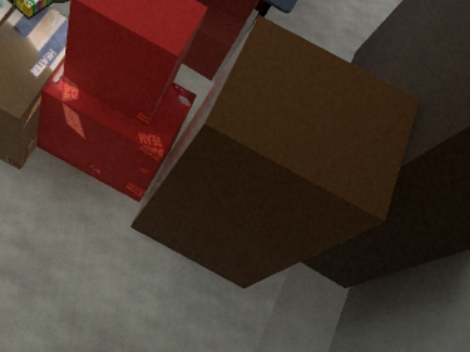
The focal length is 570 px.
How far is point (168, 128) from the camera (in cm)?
217.0
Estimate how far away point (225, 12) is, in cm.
273.3
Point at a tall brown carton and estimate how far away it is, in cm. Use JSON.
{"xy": [290, 124], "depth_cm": 161.7}
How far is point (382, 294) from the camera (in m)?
2.310
